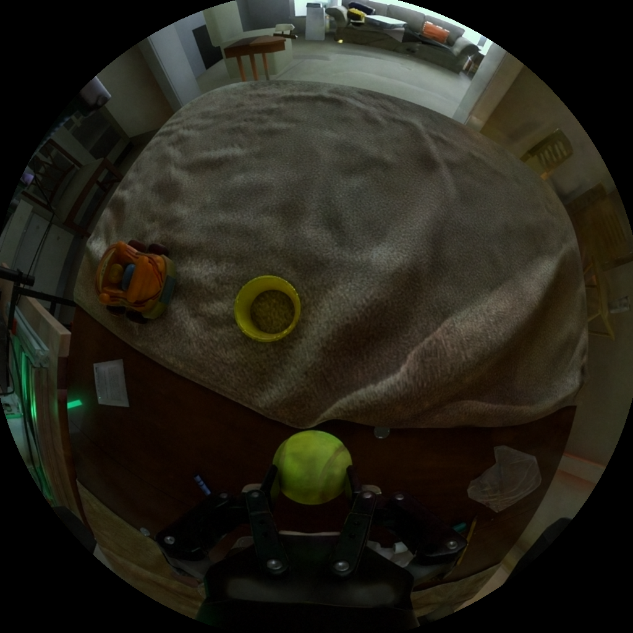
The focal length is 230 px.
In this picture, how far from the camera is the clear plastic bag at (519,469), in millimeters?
About 172 millimeters.
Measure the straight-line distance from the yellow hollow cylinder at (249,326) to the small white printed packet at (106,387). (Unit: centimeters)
About 25.7 centimeters.
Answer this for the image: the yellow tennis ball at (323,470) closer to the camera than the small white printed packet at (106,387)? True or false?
True.
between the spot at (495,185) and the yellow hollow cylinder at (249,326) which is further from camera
The spot at (495,185).
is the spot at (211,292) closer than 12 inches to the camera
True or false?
True.
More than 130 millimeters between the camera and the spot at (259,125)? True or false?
True.
